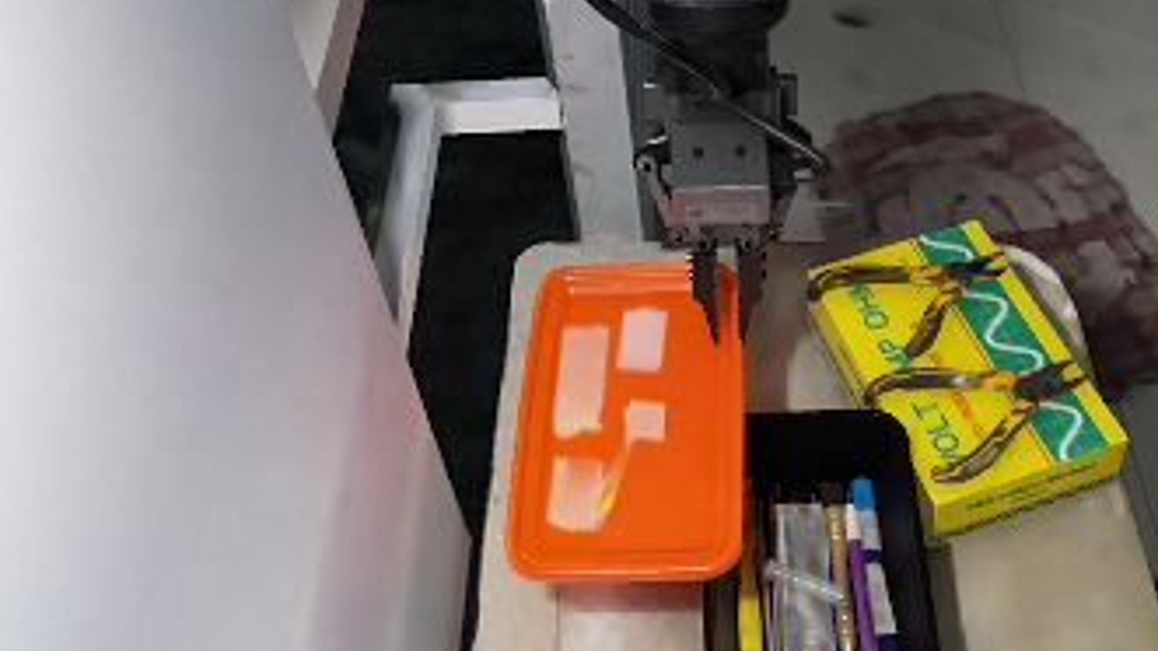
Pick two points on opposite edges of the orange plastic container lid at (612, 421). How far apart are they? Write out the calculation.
Actual size ≈ 12.0 cm
Edge pixels: (517, 421), (745, 421)
Size in pixels = 745 - 517 = 228 px
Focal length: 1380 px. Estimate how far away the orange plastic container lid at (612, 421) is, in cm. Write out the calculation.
Depth = focal length · actual size / size in pixels = 1380 · 12.0 / 228 = 72.6 cm
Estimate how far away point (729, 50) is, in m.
0.67
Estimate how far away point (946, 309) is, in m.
0.83
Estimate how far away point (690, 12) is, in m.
0.65
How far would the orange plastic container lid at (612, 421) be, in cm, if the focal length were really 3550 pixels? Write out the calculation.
Depth = focal length · actual size / size in pixels = 3550 · 12.0 / 228 = 186.8 cm
